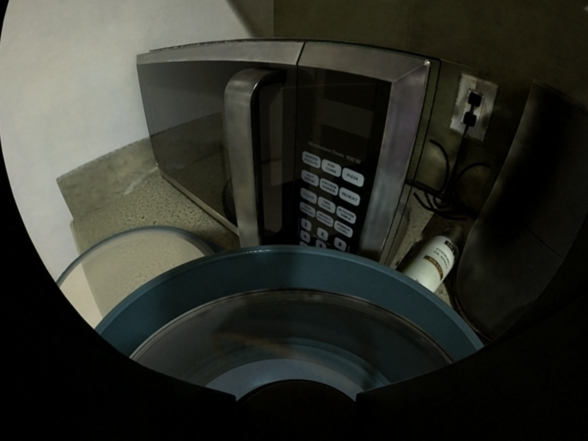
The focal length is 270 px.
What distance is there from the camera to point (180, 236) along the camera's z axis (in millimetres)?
379

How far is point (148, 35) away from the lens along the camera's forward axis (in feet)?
1.24

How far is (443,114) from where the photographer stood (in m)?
0.19

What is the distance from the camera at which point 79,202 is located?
0.41 metres

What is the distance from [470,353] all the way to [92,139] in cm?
62.4

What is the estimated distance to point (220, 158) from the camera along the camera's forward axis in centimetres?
29.8

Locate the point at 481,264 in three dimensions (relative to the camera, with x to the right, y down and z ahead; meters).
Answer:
(0.227, 0.053, 0.267)

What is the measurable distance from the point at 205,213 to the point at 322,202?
291 mm

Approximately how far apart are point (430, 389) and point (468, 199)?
1.818 feet

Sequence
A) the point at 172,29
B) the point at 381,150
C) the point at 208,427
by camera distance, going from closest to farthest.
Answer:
the point at 208,427 < the point at 381,150 < the point at 172,29

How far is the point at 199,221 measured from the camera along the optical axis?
1.423ft

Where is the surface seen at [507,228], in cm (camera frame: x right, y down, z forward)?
(23.2, 0.9, 22.7)

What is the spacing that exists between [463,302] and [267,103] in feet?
1.07

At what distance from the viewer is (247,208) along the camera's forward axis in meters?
0.23

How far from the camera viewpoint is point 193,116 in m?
0.30

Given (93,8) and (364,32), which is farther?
(364,32)

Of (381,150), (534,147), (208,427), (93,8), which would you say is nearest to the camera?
(208,427)

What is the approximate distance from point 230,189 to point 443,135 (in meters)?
0.24

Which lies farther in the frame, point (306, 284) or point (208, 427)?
point (306, 284)

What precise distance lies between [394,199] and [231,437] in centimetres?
16.8

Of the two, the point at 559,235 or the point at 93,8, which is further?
the point at 93,8

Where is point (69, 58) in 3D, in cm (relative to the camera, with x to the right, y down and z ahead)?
(-38.5, -28.3, 28.6)

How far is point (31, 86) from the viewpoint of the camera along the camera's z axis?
25.3 cm
